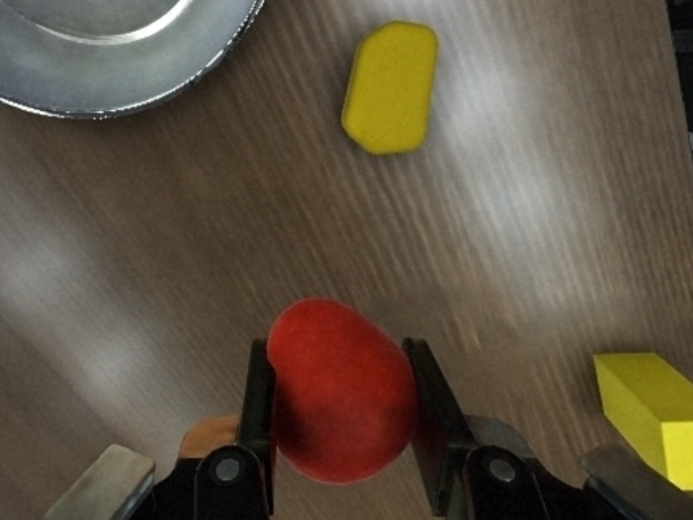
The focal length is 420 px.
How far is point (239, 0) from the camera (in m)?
0.129
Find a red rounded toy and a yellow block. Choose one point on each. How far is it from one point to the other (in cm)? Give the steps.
Red rounded toy: pixel (352, 404), depth ≈ 9.4 cm
Yellow block: pixel (685, 414), depth ≈ 16.1 cm
Offset in the image plane ≈ 14.2 cm
Depth offset = 16.1 − 9.4 = 6.7 cm
Distance = √(offset in the image plane² + depth offset²) = √(14.2² + 6.7²) = 15.7 cm
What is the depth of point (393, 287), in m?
0.185
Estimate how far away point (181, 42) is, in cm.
14.1
